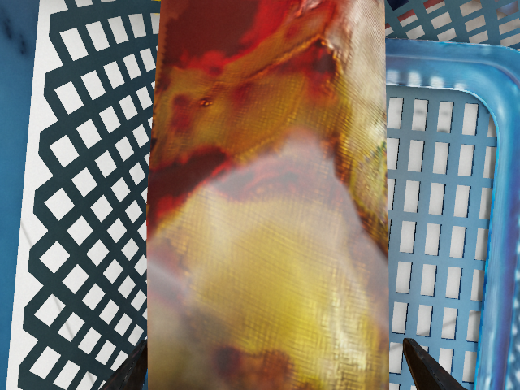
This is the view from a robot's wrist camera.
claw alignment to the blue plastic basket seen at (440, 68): 11.0 centimetres to the right; 9.6 centimetres up
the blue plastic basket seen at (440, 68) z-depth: 23.4 centimetres
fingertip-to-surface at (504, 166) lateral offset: 15.0 centimetres to the right
